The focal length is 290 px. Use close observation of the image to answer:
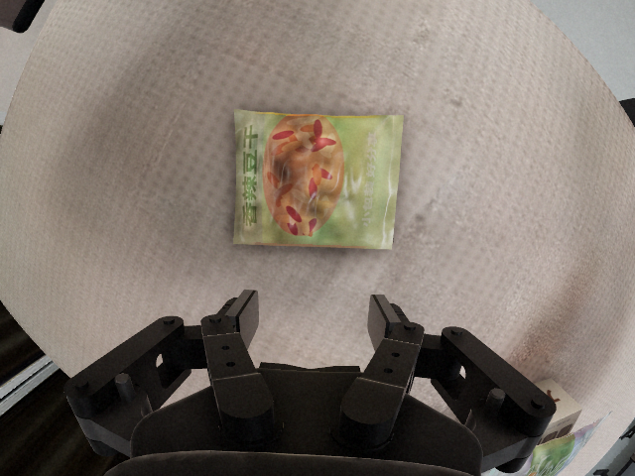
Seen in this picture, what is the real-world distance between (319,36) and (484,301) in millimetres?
239

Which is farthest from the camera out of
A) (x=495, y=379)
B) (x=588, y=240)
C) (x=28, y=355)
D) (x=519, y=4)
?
(x=28, y=355)

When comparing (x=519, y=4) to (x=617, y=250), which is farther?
(x=617, y=250)

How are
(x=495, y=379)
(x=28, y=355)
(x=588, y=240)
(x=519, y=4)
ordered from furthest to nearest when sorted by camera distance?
(x=28, y=355)
(x=588, y=240)
(x=519, y=4)
(x=495, y=379)

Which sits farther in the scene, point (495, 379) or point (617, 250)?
point (617, 250)

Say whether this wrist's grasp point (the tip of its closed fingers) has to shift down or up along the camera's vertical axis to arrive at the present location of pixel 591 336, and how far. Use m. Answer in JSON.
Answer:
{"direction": "down", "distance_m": 0.075}

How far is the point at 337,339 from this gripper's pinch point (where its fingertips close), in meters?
0.073

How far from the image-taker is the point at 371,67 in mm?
175

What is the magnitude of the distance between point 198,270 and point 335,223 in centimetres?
10.7

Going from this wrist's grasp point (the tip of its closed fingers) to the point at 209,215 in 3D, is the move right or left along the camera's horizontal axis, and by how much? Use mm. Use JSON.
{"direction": "left", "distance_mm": 74}

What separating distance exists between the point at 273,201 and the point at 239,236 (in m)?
0.036

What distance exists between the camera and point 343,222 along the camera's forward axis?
0.587 ft

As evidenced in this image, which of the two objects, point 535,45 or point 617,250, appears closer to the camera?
point 535,45

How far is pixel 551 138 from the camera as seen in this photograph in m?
0.180

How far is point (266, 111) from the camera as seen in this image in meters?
0.182

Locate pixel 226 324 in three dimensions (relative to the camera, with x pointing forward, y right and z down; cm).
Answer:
(10.4, -3.5, 3.3)

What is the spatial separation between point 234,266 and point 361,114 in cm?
13.8

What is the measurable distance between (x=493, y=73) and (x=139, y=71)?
281 mm

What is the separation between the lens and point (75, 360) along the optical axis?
0.222 meters

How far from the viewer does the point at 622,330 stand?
21.4 centimetres

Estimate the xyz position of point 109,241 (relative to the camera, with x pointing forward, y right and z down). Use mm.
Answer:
(198, -173, 3)

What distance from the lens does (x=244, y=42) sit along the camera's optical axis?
172 mm

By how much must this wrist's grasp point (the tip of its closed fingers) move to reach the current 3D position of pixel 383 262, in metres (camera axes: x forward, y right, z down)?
(0.049, 0.048, -0.022)

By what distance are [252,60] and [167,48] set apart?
0.249 ft

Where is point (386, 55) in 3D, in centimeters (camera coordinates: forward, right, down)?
(17.3, 4.9, -13.0)

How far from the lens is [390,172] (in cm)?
18.1

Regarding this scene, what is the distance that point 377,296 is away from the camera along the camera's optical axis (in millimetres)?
144
